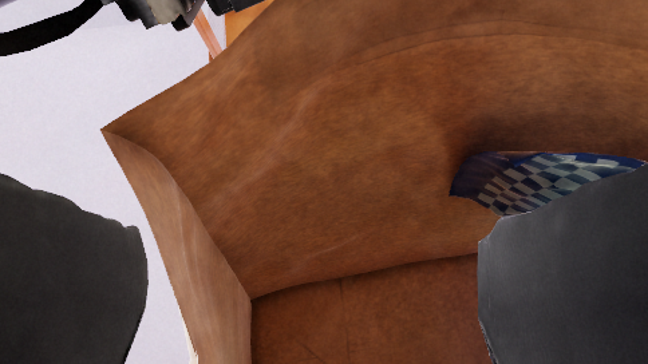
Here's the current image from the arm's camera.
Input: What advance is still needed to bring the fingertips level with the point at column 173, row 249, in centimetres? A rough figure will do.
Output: 5
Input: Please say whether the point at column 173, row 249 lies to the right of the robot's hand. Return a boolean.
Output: False
